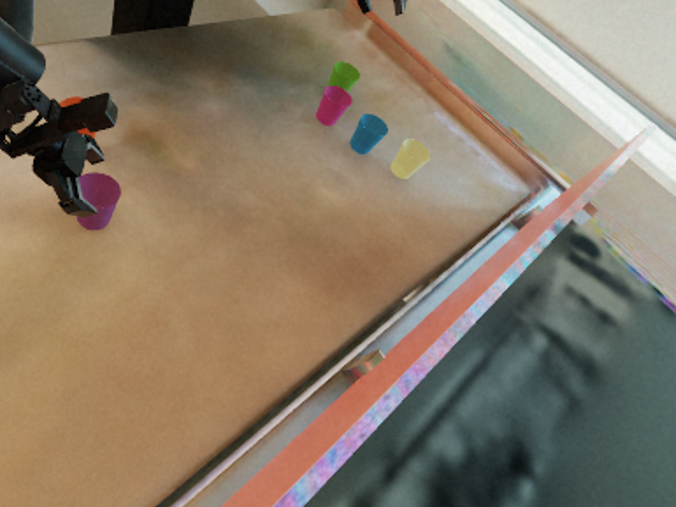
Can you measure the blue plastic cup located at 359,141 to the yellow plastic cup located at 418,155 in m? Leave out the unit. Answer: 0.166
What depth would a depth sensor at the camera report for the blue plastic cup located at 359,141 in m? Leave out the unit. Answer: 1.220
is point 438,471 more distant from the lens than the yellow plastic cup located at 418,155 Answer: No.
